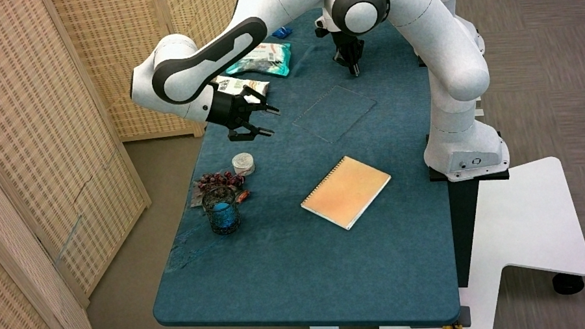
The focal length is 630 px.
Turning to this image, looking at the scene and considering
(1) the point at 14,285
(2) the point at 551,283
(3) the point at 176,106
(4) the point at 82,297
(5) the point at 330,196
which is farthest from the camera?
(4) the point at 82,297

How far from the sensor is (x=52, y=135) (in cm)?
214.1

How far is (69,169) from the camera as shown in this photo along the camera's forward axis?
2.25 m

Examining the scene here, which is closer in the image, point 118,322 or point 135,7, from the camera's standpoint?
point 118,322

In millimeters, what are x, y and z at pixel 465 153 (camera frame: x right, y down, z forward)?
(446, -29, 1638)

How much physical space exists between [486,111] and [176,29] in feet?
4.76

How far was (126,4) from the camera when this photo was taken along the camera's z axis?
2.58m

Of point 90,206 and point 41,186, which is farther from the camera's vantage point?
point 90,206

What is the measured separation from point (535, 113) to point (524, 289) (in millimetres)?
953

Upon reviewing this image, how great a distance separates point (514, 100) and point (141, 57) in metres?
1.71

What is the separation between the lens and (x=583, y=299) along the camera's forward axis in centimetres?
220.6

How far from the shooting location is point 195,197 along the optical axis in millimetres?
1760

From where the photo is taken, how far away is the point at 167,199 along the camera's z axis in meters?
2.81

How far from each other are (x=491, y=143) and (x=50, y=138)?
55.72 inches

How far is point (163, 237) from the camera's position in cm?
266.2

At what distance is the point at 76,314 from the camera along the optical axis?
217.7 centimetres

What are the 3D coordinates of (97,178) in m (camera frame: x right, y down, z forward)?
(-0.741, 0.052, 2.411)
